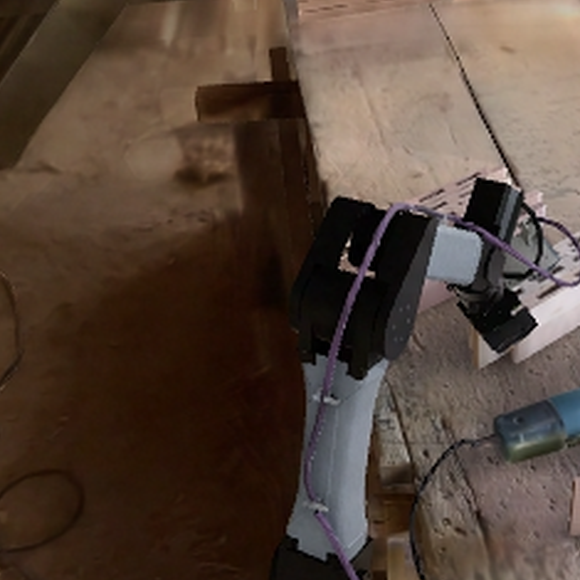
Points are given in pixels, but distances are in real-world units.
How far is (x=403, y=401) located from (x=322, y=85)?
86.4 centimetres

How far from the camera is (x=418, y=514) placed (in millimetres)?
1153

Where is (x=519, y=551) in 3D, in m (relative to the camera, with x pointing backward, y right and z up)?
(-1.102, 0.245, -0.279)

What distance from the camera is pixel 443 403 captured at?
1283 millimetres

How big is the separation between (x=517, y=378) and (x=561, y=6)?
1133mm

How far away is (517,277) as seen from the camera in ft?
3.818

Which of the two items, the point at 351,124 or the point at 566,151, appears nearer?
the point at 566,151

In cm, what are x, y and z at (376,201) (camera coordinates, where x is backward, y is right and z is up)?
(-164.4, 13.9, 14.2)

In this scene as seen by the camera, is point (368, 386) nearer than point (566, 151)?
Yes

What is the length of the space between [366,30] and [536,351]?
3.363ft

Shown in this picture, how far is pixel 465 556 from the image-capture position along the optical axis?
110.4 cm

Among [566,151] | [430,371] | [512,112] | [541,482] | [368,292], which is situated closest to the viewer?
[368,292]

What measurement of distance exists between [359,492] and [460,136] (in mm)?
986

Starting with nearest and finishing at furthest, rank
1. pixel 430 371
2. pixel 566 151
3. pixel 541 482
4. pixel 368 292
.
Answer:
pixel 368 292 < pixel 541 482 < pixel 430 371 < pixel 566 151

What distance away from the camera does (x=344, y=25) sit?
85.31 inches

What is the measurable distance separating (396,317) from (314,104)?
114.0 cm

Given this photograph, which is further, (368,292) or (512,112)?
(512,112)

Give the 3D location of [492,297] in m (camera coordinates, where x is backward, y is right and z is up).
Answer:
(-1.159, 0.229, -0.008)

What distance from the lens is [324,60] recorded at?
2.050 metres

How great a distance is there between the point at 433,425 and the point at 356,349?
17.69 inches

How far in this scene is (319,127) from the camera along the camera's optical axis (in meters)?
1.845

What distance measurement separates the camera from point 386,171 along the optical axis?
67.29 inches

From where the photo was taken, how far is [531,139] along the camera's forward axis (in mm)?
1744
